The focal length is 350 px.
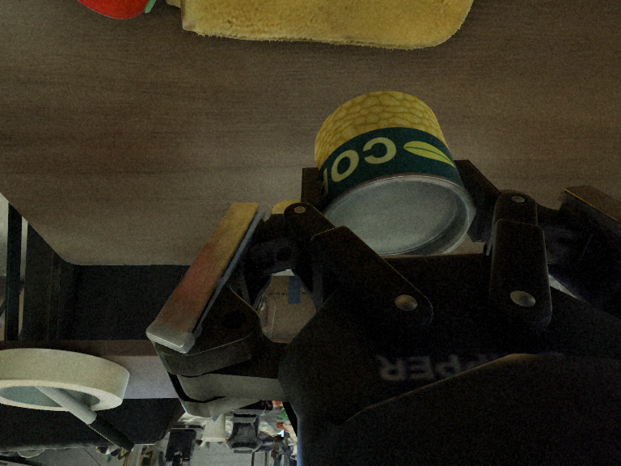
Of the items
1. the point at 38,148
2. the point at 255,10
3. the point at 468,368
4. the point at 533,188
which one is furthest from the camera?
the point at 533,188

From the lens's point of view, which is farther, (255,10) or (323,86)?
(323,86)

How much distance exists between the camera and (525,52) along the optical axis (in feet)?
0.762

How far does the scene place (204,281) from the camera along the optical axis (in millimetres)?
87

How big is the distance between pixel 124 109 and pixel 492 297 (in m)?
0.275

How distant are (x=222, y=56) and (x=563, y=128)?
10.57 inches

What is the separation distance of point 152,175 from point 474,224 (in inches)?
10.68

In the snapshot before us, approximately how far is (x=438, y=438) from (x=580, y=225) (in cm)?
10.4

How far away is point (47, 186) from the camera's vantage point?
0.315 metres

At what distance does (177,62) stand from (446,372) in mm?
245

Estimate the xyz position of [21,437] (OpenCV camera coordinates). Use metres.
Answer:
(-0.734, 0.518, 0.879)

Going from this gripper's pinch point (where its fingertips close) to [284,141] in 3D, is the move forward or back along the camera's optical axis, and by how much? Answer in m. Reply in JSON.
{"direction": "forward", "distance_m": 0.114}

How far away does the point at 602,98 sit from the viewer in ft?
0.851

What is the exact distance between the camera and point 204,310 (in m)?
0.080

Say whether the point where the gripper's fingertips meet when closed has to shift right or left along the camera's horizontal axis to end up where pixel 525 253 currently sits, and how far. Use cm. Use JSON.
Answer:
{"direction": "right", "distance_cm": 2.1}

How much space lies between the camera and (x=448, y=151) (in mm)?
145

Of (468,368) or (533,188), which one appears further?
(533,188)

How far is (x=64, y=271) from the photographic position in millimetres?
1143

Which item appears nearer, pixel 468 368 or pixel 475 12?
pixel 468 368

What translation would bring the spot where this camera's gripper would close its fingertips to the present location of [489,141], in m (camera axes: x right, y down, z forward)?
(0.114, -0.048, 0.118)

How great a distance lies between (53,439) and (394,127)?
114.4 cm

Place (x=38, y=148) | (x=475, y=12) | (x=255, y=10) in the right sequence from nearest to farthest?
(x=255, y=10) < (x=475, y=12) < (x=38, y=148)

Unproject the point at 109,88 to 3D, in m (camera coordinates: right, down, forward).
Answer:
(-0.142, -0.102, 0.245)

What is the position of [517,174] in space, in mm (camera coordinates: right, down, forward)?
(189, -54, 317)

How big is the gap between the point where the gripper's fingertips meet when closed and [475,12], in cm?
13.4

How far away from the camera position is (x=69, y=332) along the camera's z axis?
103.9 centimetres

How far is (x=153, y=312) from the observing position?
3.587 ft
